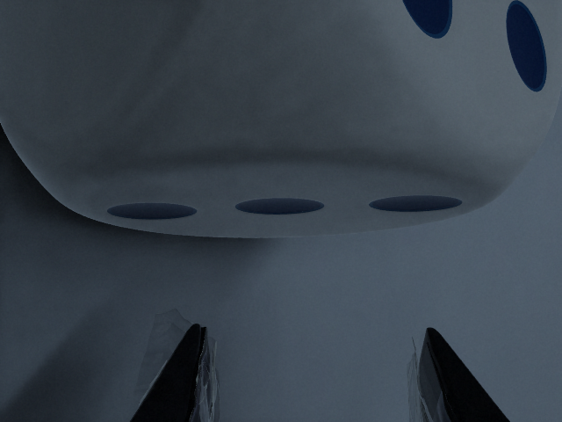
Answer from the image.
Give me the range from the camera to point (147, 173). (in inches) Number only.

3.4

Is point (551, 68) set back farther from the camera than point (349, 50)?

Yes.

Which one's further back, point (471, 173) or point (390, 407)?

point (390, 407)

